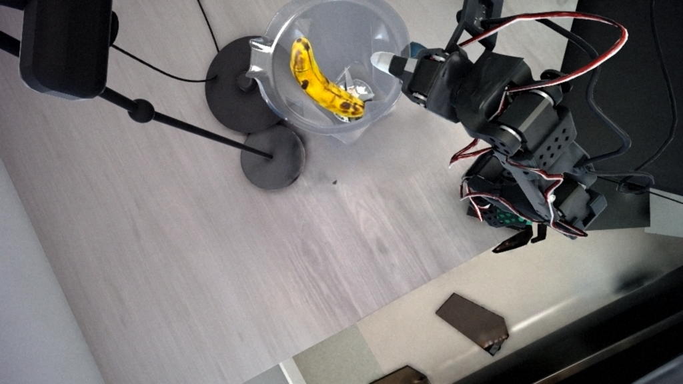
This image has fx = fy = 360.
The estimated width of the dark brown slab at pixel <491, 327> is 4.7 in.
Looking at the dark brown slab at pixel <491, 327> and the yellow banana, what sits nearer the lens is the yellow banana.
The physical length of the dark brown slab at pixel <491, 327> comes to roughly 9.1 in.
